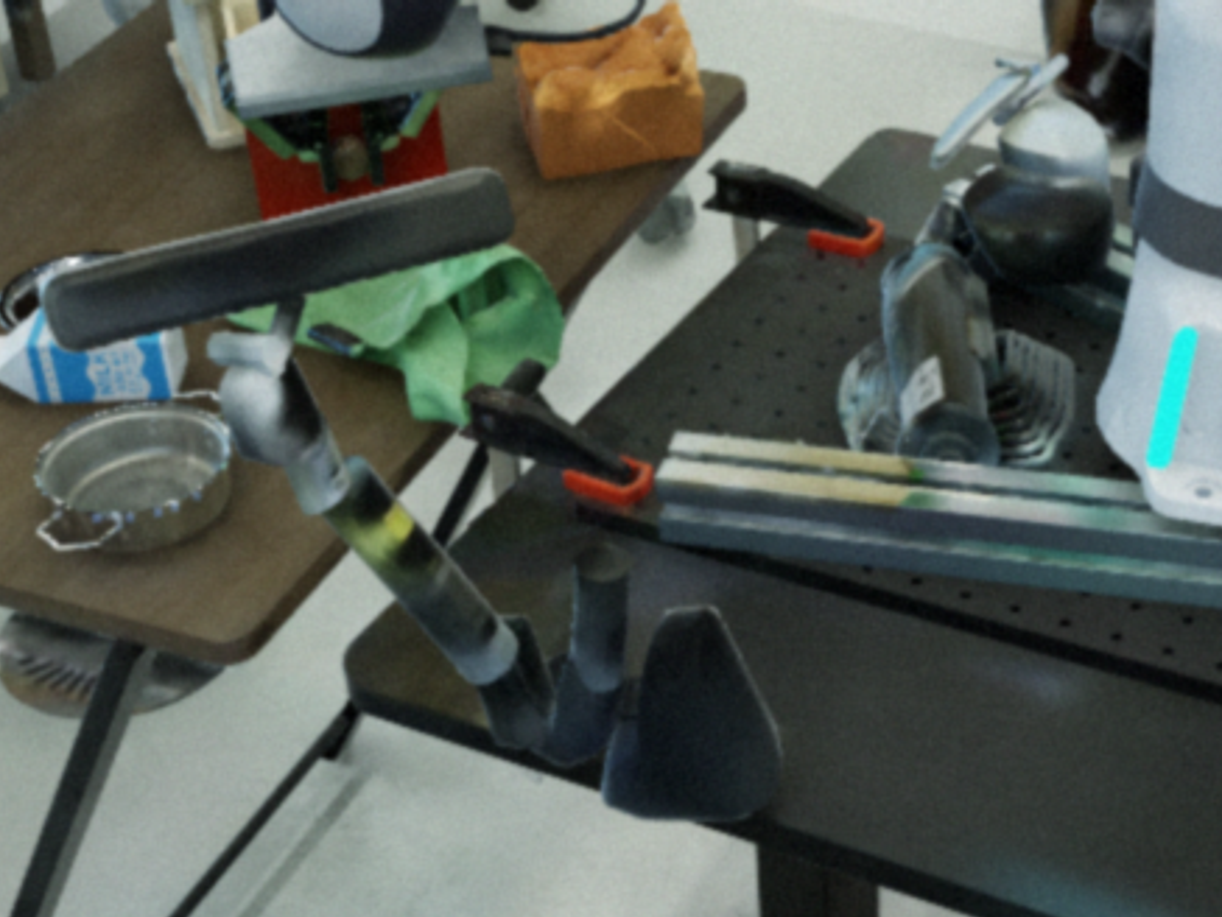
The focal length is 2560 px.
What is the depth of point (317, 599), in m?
2.408
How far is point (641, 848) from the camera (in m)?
2.132
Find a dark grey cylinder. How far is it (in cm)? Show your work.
Position in the image: (943, 308)
Edges: (870, 344), (1073, 367)
Span in the image = sqrt((1073 - 870)**2 + (367 - 344)**2) = 204 px
Physical span ~ 11.0 cm
Depth = focal length * physical span / span in the image = 2560 * 11.0 / 204 = 138.0 cm
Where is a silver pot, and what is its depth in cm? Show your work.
Position in the image: (99, 476)
Edges: (44, 494), (228, 459)
Span in the image = sqrt((228 - 44)**2 + (494 - 459)**2) = 187 px
Physical span ~ 9.9 cm
Depth = focal length * physical span / span in the image = 2560 * 9.9 / 187 = 135.5 cm
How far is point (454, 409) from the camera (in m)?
1.345
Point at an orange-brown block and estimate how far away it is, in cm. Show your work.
Position in the image: (571, 104)
Edges: (520, 109), (698, 76)
Span in the image = sqrt((698 - 520)**2 + (109 - 76)**2) = 181 px
Physical span ~ 11.6 cm
Depth = focal length * physical span / span in the image = 2560 * 11.6 / 181 = 164.1 cm
